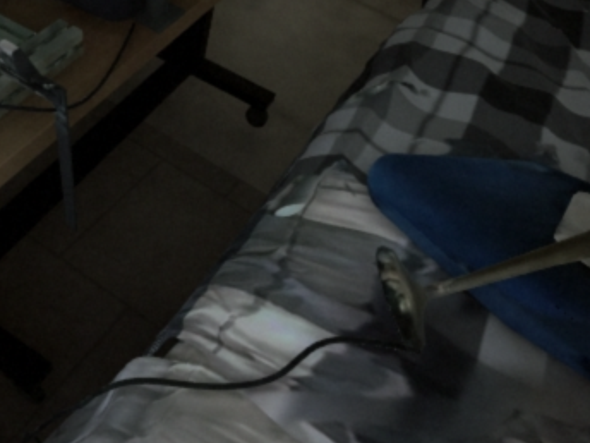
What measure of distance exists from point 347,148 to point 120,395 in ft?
1.526

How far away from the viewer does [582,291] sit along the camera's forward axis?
686 millimetres

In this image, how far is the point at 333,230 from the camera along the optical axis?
2.210 feet

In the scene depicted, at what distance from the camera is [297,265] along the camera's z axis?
0.625 m

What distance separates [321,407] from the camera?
52.6 cm

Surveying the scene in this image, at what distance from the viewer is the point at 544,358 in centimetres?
65.4

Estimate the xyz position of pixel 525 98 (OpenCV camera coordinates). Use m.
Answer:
(0.377, -0.206, 0.961)

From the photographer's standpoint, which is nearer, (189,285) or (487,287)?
(487,287)

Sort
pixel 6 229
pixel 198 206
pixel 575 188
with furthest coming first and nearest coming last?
pixel 198 206 → pixel 6 229 → pixel 575 188

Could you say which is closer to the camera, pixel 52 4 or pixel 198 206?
pixel 52 4

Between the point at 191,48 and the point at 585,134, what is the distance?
3.585 ft

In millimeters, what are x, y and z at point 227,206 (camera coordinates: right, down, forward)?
(-204, -42, 1492)

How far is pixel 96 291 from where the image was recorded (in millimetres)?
1206

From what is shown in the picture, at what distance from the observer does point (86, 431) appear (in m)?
0.549

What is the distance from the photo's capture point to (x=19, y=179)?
4.341ft

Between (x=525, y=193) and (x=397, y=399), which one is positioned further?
(x=525, y=193)

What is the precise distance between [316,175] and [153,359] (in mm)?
352

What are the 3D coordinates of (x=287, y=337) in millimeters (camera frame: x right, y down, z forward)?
(-11, 126, 564)

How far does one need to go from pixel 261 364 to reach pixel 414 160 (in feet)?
1.198

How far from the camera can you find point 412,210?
68.5 cm

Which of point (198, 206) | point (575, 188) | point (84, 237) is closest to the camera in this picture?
point (575, 188)

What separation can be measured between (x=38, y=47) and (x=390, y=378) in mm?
562

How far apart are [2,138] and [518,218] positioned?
2.128ft
